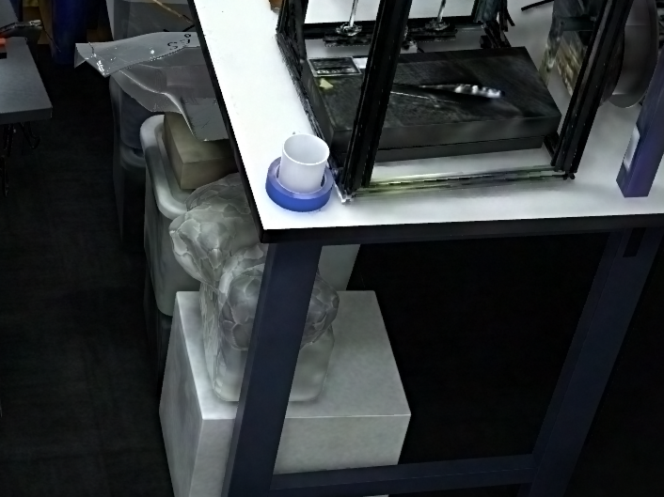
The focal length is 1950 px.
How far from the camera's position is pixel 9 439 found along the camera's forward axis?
3685mm

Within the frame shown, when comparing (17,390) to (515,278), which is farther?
(515,278)

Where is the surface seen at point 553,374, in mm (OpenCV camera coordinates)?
(459, 261, 4047)

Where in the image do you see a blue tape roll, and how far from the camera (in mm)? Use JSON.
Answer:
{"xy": [290, 203], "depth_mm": 2953}

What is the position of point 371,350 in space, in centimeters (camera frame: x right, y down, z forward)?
(7.3, 18.6, 355.0)

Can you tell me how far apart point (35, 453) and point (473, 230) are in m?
1.09

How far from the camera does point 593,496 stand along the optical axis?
3.82 metres

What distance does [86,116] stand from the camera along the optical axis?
4396mm

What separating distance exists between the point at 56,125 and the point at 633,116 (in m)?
1.56

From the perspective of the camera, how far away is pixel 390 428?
11.388ft

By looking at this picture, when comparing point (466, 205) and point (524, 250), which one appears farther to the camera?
point (524, 250)

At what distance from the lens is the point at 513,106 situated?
3.11 metres

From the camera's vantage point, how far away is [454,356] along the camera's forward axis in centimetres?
403.7

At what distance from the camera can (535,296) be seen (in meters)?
4.21

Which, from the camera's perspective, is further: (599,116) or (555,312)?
(555,312)

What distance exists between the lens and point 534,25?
3418 mm

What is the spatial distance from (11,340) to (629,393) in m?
1.27

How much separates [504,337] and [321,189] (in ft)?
4.02
